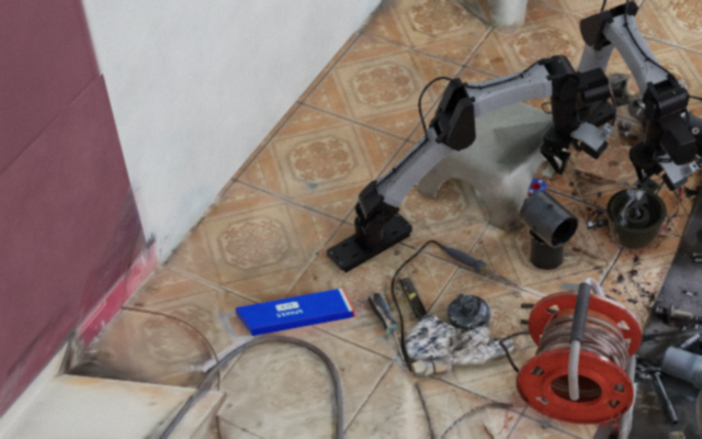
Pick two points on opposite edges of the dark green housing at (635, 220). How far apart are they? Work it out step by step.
Actual span ≈ 13.7 cm
Opposite edges: (612, 196), (655, 240)
Span in the image = √((655 - 612)² + (240 - 196)²) = 62 px
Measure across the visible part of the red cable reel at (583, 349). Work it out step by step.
Actual span ≈ 29.2 cm
Opposite edges: (569, 422), (597, 282)
Span in the image = √((597 - 569)² + (422 - 282)²) = 143 px
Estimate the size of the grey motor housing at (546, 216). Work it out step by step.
Actual span ≈ 13.2 cm
Opposite edges: (525, 199), (571, 237)
Span in the image = √((571 - 525)² + (237 - 199)²) = 60 px
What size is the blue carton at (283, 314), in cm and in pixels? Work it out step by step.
Actual span ≈ 23.8 cm
Opposite edges: (242, 322), (349, 302)
Span in the image = √((349 - 242)² + (322 - 302)²) = 109 px
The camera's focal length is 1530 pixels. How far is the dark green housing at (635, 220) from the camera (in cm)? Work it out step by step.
Distance = focal length · actual span / span in the image = 1530 · 13.7 / 62 = 338.1 cm
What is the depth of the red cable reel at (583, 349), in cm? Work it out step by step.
Distance = focal length · actual span / span in the image = 1530 · 29.2 / 143 = 312.4 cm
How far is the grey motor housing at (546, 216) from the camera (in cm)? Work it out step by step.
Distance = focal length · actual span / span in the image = 1530 · 13.2 / 60 = 336.6 cm
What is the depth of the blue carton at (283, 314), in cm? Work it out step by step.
Distance = focal length · actual span / span in the image = 1530 · 23.8 / 109 = 334.1 cm
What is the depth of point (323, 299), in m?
3.37
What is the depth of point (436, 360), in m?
3.21
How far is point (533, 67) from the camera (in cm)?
326.4
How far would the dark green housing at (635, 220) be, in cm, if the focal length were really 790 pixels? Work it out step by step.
Distance = focal length · actual span / span in the image = 790 · 13.7 / 62 = 174.6 cm
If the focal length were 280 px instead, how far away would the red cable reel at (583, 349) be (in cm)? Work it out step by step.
Distance = focal length · actual span / span in the image = 280 · 29.2 / 143 = 57.2 cm
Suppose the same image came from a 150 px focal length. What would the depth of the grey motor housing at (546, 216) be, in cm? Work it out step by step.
Distance = focal length · actual span / span in the image = 150 · 13.2 / 60 = 33.0 cm
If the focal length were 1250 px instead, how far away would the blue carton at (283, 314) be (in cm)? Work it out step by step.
Distance = focal length · actual span / span in the image = 1250 · 23.8 / 109 = 272.9 cm
